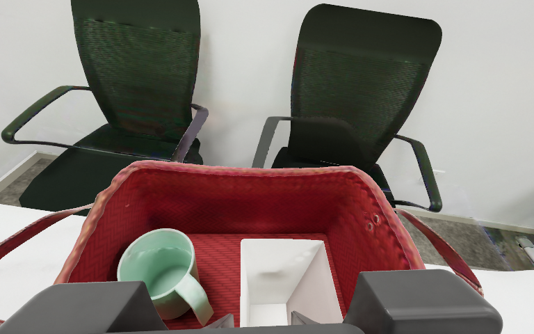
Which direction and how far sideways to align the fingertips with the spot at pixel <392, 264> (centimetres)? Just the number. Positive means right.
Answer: 16.5
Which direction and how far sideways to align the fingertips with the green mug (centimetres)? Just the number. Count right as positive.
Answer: -14.2
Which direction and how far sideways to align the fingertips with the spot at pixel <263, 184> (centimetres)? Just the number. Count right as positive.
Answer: 0.4
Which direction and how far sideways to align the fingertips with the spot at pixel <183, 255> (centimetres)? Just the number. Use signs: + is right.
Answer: -11.9
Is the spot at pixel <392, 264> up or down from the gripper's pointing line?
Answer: down
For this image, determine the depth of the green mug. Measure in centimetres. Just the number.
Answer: 36.2
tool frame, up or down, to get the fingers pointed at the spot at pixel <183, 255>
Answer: down
